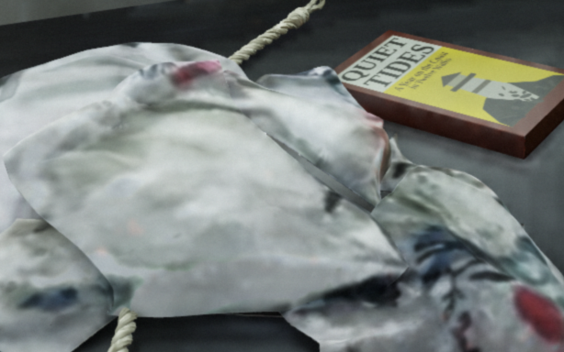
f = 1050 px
For the cord at pixel (302, 14) versus the yellow book at pixel (534, 100), closer to the camera is the yellow book.
Compared with point (129, 181), point (437, 120) is farther from the lens by 14.1 centimeters.
As far as I can tell, point (126, 281) is 63.3 centimeters from the camera.
distance from point (437, 120) to the cord at pixel (302, 14) is roughly 23.9 centimeters
Looking at point (153, 165) and point (383, 79), the camera sits closer to point (153, 165).
The z-distance from the camera to point (129, 208) is 64.3 centimeters.
Seen from the camera, point (508, 126) lies at a depth of 76.1 centimeters.
distance from point (383, 79) to the yellow book at pixel (534, 100) is roughly 12.1 centimeters
